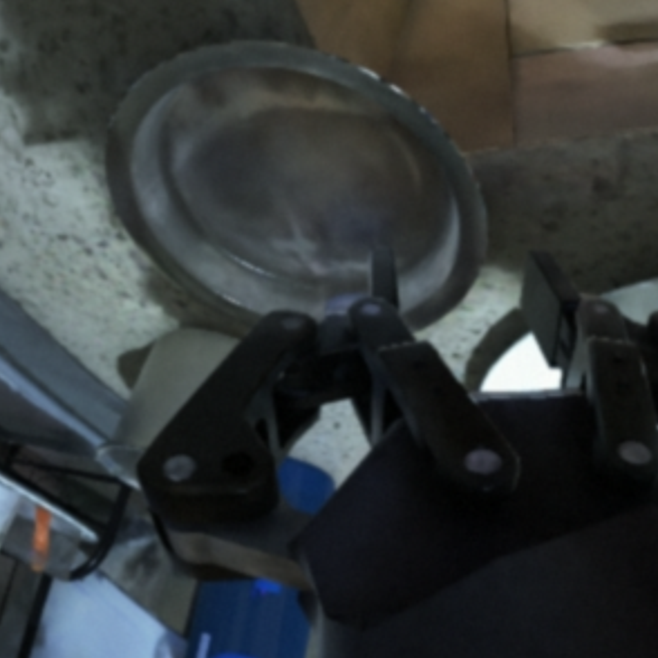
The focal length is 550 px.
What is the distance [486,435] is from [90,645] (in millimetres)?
522

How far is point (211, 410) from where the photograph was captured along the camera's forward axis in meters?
0.098

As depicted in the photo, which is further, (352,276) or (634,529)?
(352,276)

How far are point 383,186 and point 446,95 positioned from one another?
0.134m

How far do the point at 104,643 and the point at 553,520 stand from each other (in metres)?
0.510

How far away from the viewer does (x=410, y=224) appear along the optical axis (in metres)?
0.204

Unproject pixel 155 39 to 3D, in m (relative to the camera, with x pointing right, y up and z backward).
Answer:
(-0.061, 0.097, -0.162)

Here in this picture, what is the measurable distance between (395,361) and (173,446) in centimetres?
4.3

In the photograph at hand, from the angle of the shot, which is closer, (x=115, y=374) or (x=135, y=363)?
(x=135, y=363)

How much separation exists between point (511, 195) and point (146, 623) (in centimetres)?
46.1

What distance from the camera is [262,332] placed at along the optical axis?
0.121 metres

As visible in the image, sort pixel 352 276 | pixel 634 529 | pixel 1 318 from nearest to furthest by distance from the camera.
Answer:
1. pixel 634 529
2. pixel 352 276
3. pixel 1 318

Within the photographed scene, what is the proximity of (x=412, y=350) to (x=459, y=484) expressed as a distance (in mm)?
35

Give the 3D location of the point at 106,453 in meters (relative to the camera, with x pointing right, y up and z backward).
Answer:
(-0.127, -0.071, -0.289)

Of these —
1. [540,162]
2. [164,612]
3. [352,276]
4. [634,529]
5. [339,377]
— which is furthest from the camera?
[164,612]

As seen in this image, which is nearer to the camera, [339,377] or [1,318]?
[339,377]

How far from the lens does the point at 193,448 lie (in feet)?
0.295

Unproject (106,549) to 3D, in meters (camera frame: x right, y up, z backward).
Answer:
(-0.221, -0.214, -0.477)

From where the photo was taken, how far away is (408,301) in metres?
0.217

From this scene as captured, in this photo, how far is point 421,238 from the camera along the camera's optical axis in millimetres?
210

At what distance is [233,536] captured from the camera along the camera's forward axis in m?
0.085

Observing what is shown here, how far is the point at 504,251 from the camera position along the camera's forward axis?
0.678ft

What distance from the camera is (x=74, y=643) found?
44.0 cm
